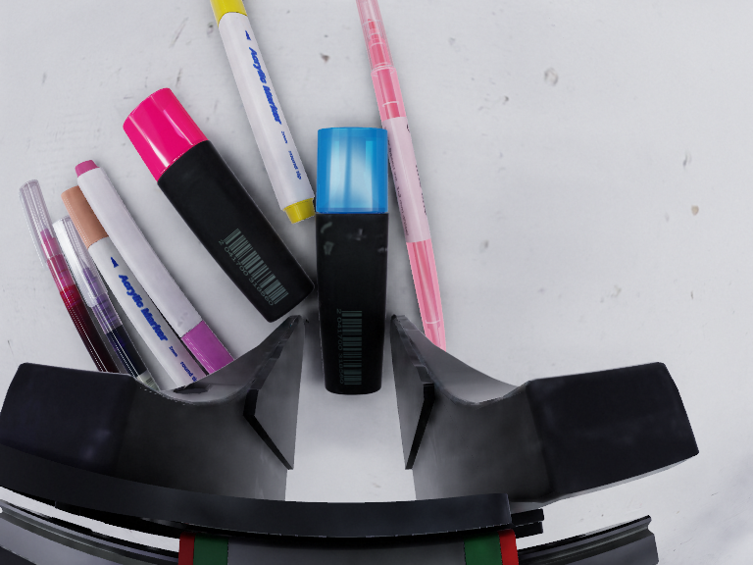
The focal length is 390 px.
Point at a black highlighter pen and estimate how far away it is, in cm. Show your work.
Pixel: (353, 327)
Edge pixels: (317, 303), (386, 303)
Span in the image = 386 - 317 = 69 px
Physical span ≈ 2.6 cm
Depth = focal length · physical span / span in the image = 390 · 2.6 / 69 = 14.7 cm
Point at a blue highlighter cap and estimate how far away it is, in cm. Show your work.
Pixel: (344, 176)
Edge pixels: (351, 126), (351, 212)
Span in the image = 212 - 126 = 86 px
Physical span ≈ 3.1 cm
Depth = focal length · physical span / span in the image = 390 · 3.1 / 86 = 14.1 cm
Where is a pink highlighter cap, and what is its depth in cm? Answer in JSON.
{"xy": [165, 128], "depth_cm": 12.7}
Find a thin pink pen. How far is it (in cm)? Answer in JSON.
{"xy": [405, 190], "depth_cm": 14.3}
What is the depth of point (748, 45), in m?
0.138
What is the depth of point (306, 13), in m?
0.136
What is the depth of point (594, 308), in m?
0.167
